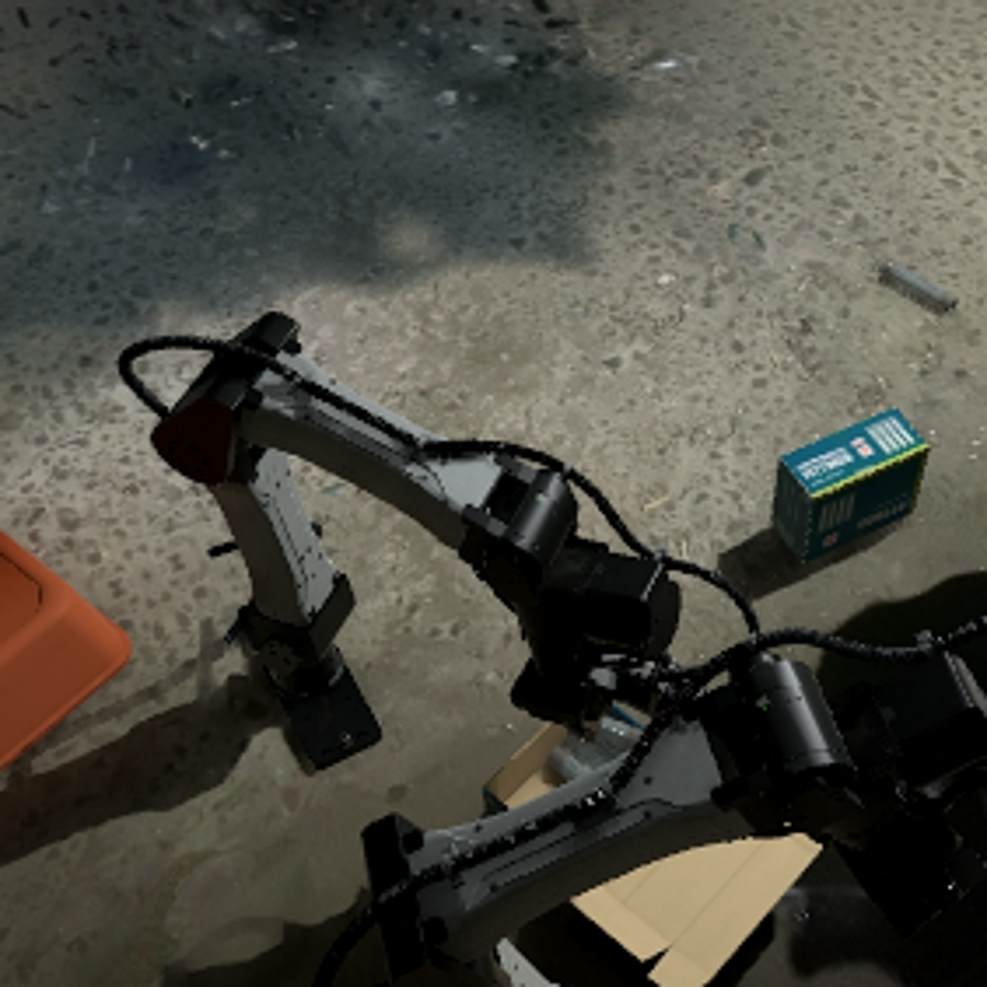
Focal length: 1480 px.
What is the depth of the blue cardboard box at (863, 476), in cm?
150.5
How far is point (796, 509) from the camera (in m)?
1.461
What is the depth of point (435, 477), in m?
1.046
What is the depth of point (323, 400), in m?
1.035
